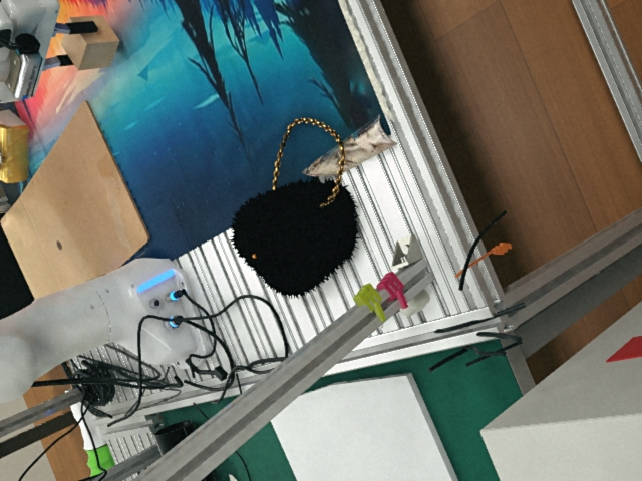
How far away does the light brown sheet at <80, 208> sit from the point where this was shot?
Answer: 145.0 centimeters, roughly.
How far away does the black fluffy bag at <313, 242> sit from the point where this was shot?
Answer: Roughly 92.2 centimeters.
Is the wooden block at <88, 53> further back in the scene than point <529, 95>? Reply YES or NO.
Answer: NO.
If I'm looking through this camera, how far away is point <567, 420>?
Answer: Its depth is about 68.3 centimeters.
